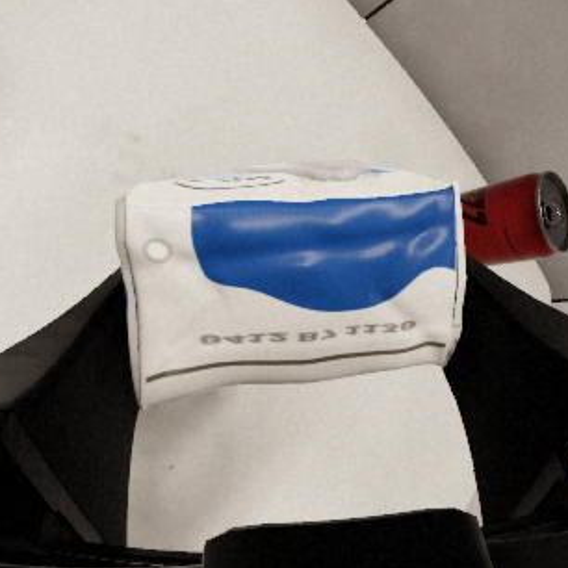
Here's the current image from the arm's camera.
- Of the two, the surface at (99, 147) and the surface at (355, 450), which is closest to the camera?
- The surface at (99, 147) sits closer.
- camera to the surface at (400, 509) distance pls
- I'd say 364 millimeters.
- Estimate the distance that separates the surface at (26, 116) and the surface at (355, 450).
- They're about 328 millimeters apart.
- How far back from the lens is the surface at (503, 338)?
- Roughly 79 millimeters.
- Please estimate how far the surface at (494, 54) lies from the surface at (99, 147).
- Close to 323 millimeters.
- For this photo, is the surface at (494, 54) or the surface at (140, 236) closer to the camera?
- The surface at (140, 236) is nearer the lens.
- So how far away from us is the surface at (26, 116) in this picture?
- 236 millimeters or so.
